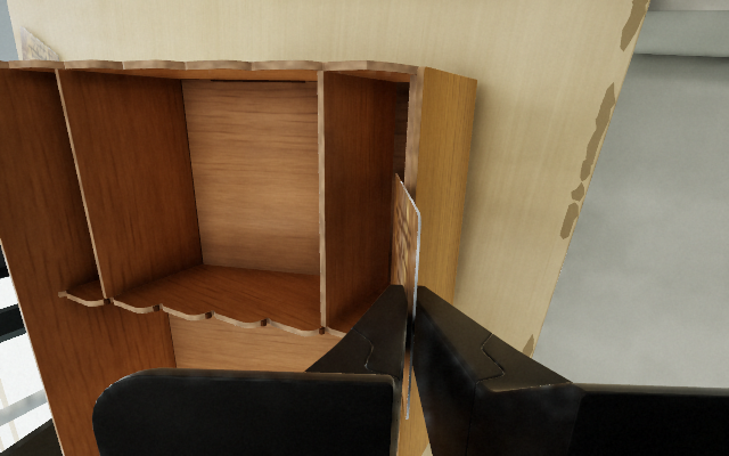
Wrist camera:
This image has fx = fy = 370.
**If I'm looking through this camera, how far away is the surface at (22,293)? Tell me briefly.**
0.151 m.

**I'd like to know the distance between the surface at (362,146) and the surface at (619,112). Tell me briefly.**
~0.204 m

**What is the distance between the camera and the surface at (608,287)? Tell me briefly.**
Looks like 0.273 m.

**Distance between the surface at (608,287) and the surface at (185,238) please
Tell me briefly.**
It's about 0.286 m.

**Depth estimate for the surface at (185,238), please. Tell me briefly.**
It's about 0.183 m away.

